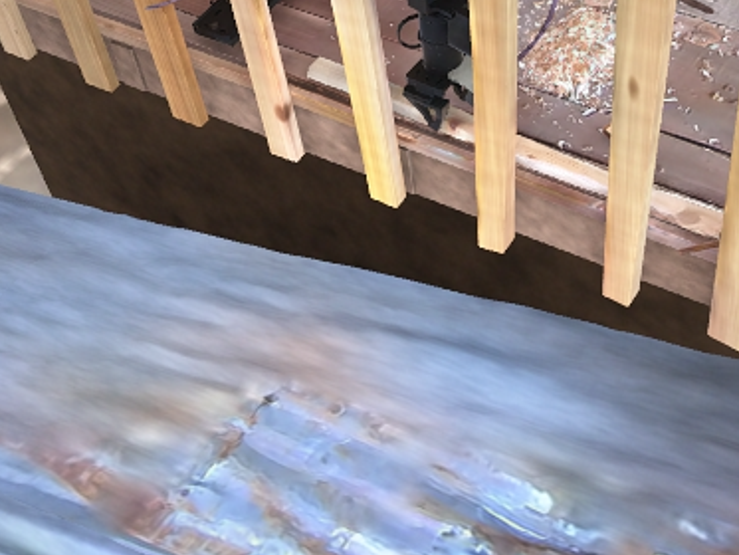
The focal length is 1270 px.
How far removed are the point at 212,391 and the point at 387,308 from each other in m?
0.346

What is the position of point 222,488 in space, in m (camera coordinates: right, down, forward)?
(-0.241, 0.348, 2.101)

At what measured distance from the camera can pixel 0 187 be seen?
115.27 inches

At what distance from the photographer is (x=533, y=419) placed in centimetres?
206.4

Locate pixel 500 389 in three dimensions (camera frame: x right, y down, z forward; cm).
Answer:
(21.9, 18.7, 211.8)

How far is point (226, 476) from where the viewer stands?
83.44 inches

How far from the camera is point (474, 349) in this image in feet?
7.186

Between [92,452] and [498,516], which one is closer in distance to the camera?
[498,516]

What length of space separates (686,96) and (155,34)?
0.838 m

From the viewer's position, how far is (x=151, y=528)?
6.831ft

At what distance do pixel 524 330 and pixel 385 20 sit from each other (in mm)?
577

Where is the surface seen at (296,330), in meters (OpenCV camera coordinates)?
(-0.135, 0.097, 2.344)

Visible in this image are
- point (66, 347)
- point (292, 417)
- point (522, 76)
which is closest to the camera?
point (522, 76)

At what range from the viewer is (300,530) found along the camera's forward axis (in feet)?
6.567

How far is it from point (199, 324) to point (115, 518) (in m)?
0.449

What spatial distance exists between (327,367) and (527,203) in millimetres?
579

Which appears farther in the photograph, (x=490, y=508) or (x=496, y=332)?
(x=496, y=332)

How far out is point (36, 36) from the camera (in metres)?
2.336

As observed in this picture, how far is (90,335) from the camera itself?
247.5 cm

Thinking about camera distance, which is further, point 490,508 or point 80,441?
point 80,441

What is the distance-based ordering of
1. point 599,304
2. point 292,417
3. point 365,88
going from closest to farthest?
point 365,88
point 292,417
point 599,304

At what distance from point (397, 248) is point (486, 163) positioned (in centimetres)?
186.2

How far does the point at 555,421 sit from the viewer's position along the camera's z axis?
205.2cm
